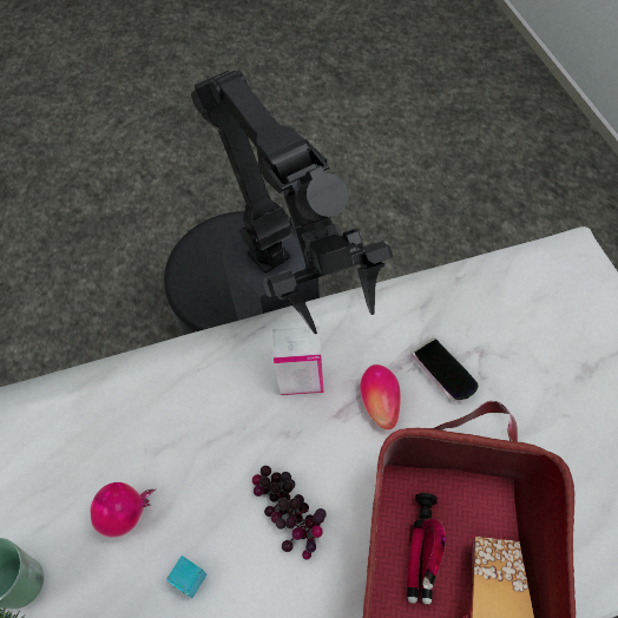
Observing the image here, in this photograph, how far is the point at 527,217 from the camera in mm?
2284

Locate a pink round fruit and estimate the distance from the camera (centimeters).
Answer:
[109, 501], 103.8 centimeters

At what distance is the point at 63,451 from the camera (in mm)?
1167

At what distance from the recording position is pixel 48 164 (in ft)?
8.22

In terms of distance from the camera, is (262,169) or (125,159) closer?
(262,169)

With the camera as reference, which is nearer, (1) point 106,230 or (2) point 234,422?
(2) point 234,422

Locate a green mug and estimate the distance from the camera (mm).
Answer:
(0,566), 1054 mm

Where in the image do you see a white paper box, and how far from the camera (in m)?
(300, 359), 1.096 m

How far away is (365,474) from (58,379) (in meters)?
0.58

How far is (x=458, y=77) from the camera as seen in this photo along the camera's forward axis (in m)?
2.65

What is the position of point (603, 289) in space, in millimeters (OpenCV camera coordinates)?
(552, -37, 1289)

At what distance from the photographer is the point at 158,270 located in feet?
7.33

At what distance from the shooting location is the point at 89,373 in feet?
4.09

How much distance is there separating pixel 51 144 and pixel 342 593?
212.4 centimetres

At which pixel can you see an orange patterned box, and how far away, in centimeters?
(501, 604), 94.7 centimeters

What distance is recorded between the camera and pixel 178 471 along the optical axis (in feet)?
3.74

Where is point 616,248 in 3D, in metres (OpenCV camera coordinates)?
(0.988, -0.196, 2.205)

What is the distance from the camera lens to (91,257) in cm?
227.4

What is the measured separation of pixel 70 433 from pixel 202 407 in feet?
0.76

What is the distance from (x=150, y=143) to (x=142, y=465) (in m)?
1.68

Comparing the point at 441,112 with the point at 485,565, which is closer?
the point at 485,565
